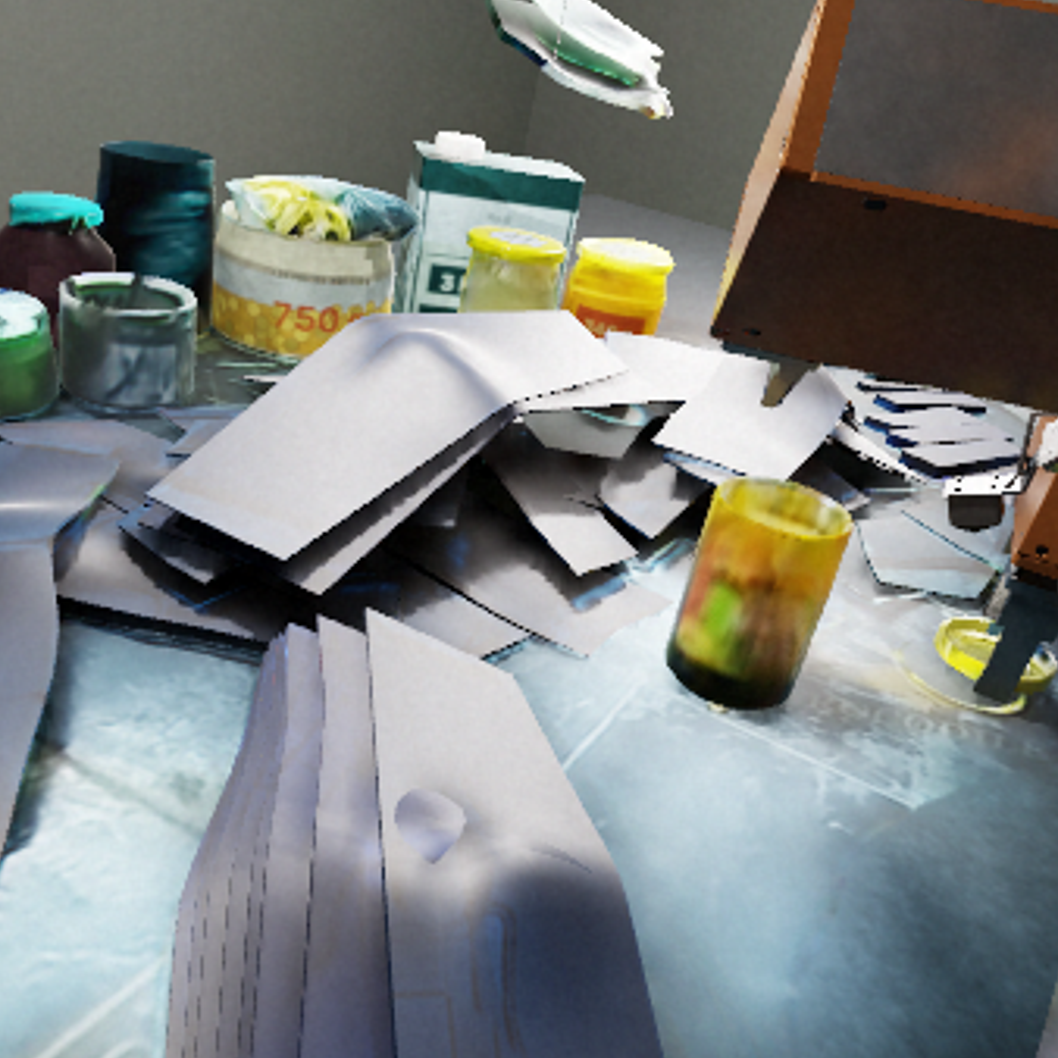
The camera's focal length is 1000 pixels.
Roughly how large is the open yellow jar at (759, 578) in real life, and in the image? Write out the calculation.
Actual span ≈ 10.9 cm
Edges: (714, 703), (794, 482)
Apparent span = √((794 − 714)² + (703 − 482)²) = 235 px
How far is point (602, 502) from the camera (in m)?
0.577
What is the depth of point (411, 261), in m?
0.822
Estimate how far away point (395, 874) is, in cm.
26.6
